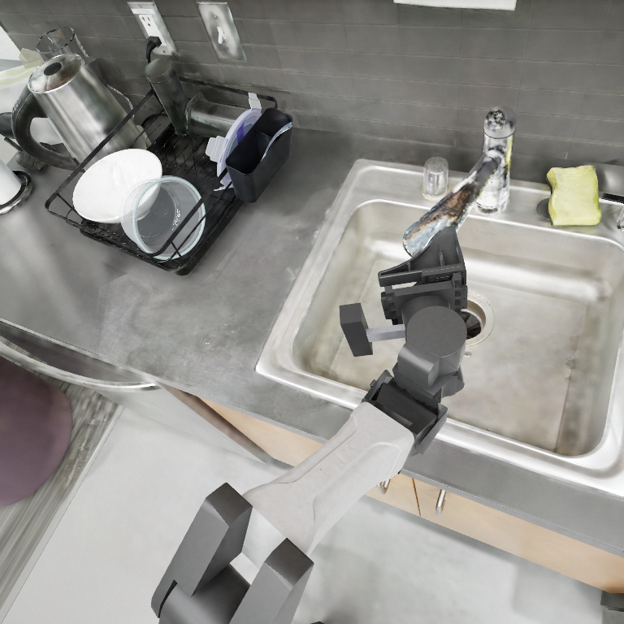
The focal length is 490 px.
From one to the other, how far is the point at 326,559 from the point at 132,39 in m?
1.422

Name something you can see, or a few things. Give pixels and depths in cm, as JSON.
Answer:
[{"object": "steel electric kettle", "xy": [65, 86], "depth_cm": 91.8}, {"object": "black rack", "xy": [244, 166], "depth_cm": 91.8}, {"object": "faucet spout", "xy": [492, 164], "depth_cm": 67.2}, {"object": "yellow sponge", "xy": [571, 210], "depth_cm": 79.0}, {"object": "snap lid", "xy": [214, 150], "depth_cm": 83.3}]

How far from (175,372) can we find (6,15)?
0.953 meters

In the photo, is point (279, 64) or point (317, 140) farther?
point (317, 140)

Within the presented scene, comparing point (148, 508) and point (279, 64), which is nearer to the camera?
point (279, 64)

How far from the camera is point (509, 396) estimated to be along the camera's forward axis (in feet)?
2.714

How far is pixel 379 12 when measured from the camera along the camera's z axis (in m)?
0.777

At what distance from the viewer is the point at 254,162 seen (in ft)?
3.106

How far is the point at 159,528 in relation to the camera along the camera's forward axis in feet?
5.185

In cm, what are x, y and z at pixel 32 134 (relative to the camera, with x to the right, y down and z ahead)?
(-68.8, -43.8, 121.0)

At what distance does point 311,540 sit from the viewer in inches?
14.19

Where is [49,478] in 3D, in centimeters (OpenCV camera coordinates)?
(-93.6, 59.3, 175.1)

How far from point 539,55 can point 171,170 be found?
0.735 metres

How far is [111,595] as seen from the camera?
1513 mm

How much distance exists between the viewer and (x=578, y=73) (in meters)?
0.739

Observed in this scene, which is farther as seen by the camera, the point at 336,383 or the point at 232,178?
the point at 232,178

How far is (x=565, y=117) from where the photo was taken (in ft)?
2.654

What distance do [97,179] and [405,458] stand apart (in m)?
0.813
